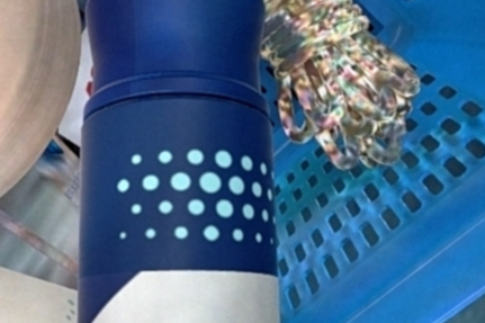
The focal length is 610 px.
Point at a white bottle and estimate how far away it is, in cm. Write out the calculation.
Location: (158, 159)
Edges: (77, 312), (279, 312)
Apparent size = 279 - 77 = 202 px
Actual size: about 4.6 cm
Depth = focal length * actual size / apparent size = 610 * 4.6 / 202 = 13.9 cm
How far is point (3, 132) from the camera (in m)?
0.167
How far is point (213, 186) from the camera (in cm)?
13.1
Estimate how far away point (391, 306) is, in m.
0.163
